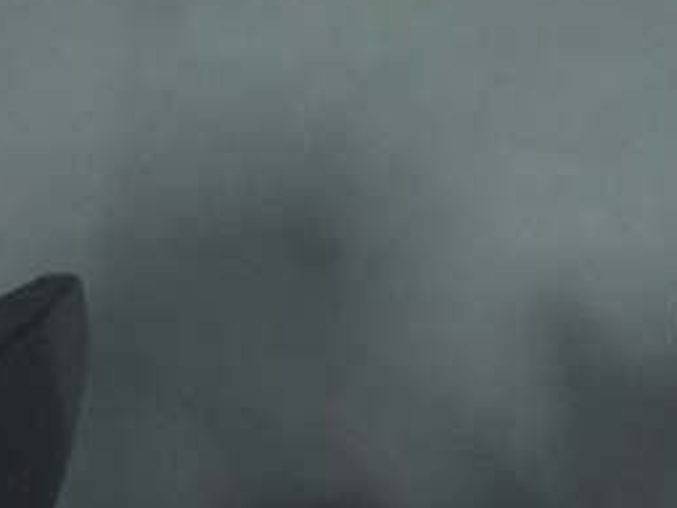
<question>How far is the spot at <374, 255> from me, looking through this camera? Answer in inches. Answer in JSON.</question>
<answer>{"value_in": 7.0}</answer>
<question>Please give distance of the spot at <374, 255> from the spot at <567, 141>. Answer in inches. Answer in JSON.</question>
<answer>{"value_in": 1.7}</answer>
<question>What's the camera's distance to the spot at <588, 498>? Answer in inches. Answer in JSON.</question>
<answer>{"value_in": 7.1}</answer>
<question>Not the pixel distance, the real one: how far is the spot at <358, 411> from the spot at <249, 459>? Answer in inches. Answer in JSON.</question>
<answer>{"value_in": 0.9}</answer>
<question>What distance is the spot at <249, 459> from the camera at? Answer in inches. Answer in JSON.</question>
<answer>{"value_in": 7.0}</answer>
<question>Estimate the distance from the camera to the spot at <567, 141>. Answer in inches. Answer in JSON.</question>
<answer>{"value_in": 7.0}</answer>
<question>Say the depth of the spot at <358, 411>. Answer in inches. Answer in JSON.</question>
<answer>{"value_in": 7.0}</answer>
